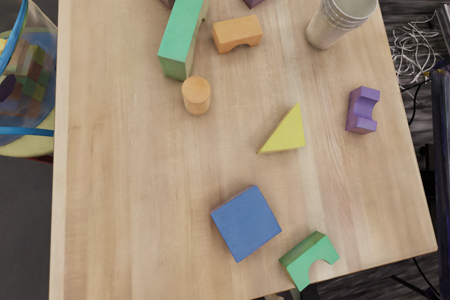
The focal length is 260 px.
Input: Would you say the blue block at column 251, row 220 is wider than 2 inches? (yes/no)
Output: yes
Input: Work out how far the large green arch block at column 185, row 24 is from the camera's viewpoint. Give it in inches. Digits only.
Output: 14.3
